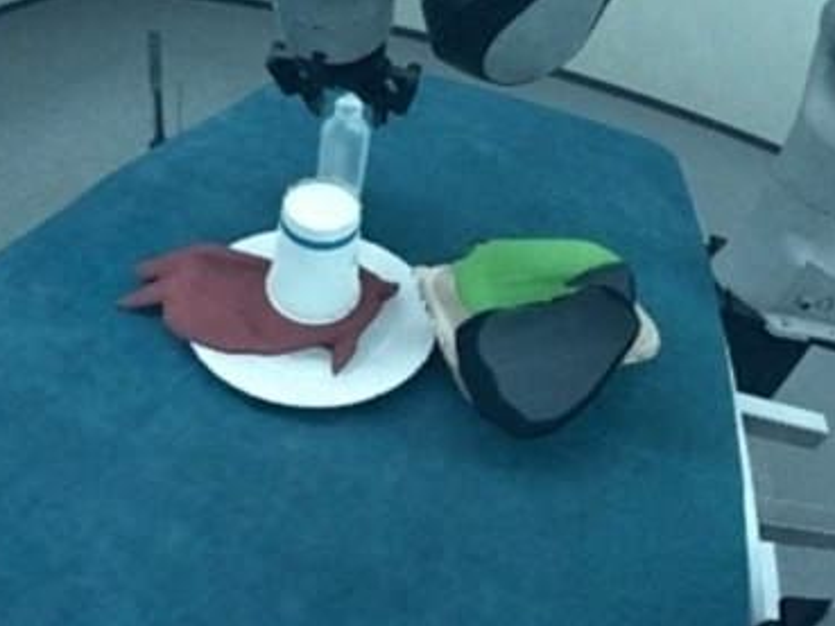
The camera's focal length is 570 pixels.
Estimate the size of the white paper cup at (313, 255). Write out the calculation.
Real span ≈ 10.2 cm
Endpoints: (313, 178), (313, 322)
Span in pixels = 322 - 178 = 144 px
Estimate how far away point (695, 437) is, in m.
0.412
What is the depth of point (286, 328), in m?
0.390
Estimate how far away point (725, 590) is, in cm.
29.8
